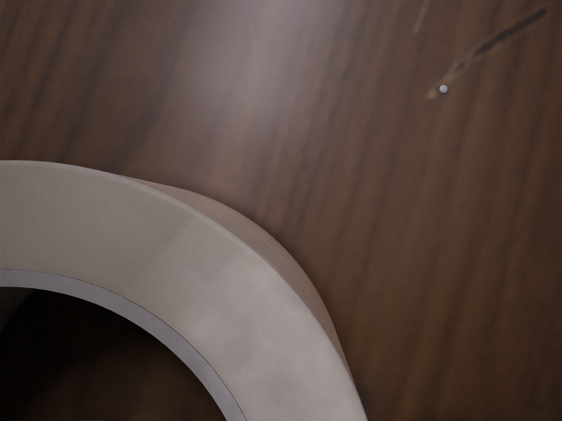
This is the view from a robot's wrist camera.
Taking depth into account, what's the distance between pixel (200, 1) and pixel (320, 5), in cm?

3.2 centimetres

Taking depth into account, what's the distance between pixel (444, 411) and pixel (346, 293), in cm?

4.0 centimetres

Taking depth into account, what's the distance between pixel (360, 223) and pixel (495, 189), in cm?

3.6 centimetres

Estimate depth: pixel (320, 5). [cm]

11.5 centimetres

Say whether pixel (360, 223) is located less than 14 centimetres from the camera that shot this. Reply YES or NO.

YES

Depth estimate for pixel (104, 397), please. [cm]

11.6 centimetres

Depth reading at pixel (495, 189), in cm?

11.4 centimetres

